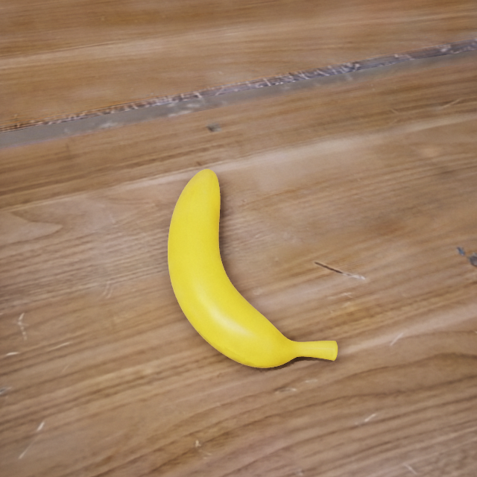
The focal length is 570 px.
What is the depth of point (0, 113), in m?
0.48
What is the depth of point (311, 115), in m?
0.51
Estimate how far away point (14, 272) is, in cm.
39.8
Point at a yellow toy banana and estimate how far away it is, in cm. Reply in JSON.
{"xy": [204, 264], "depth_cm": 37.2}
